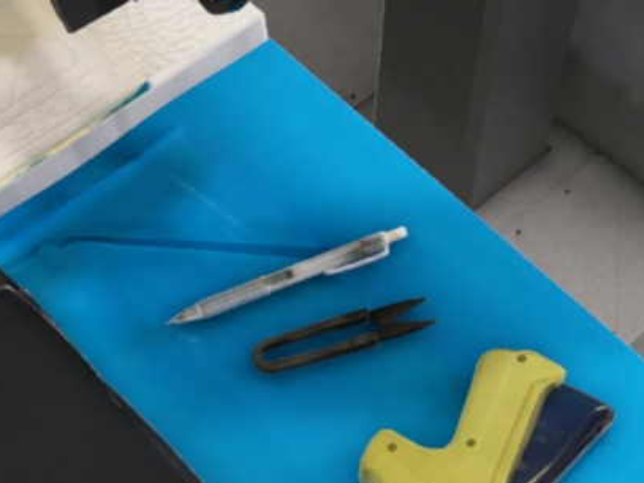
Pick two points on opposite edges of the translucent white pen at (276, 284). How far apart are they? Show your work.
Physical size: about 14.3 cm
Edge pixels: (172, 324), (406, 235)
Apparent size = sqrt((406 - 172)^2 + (324 - 235)^2) = 250 px
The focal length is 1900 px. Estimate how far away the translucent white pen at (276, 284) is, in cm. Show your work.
Distance = focal length * physical size / apparent size = 1900 * 14.3 / 250 = 108.7 cm
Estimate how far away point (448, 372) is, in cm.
103.6
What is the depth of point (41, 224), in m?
1.069
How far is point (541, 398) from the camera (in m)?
1.006
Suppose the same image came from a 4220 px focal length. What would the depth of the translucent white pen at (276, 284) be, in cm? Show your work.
Distance = focal length * physical size / apparent size = 4220 * 14.3 / 250 = 241.4 cm
